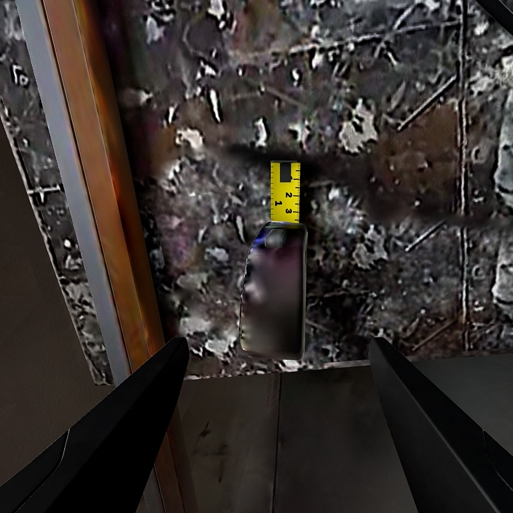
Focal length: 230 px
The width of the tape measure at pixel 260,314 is 3.0cm.
